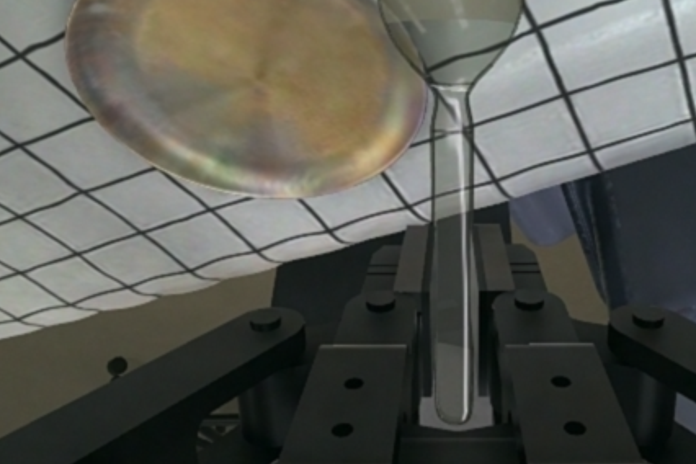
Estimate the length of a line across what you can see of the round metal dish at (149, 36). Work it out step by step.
Real size ≈ 13.5 cm
Opposite edges: (68, 16), (424, 118)
Apparent size = √((424 - 68)² + (118 - 16)²) = 370 px
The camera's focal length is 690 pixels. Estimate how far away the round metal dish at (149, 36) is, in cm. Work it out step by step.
Depth = focal length · real size / apparent size = 690 · 13.5 / 370 = 25.2 cm
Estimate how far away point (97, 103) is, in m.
0.275
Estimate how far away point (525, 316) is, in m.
0.111
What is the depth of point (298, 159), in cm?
31.5
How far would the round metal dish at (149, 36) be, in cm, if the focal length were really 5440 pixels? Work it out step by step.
Depth = focal length · real size / apparent size = 5440 · 13.5 / 370 = 198.5 cm
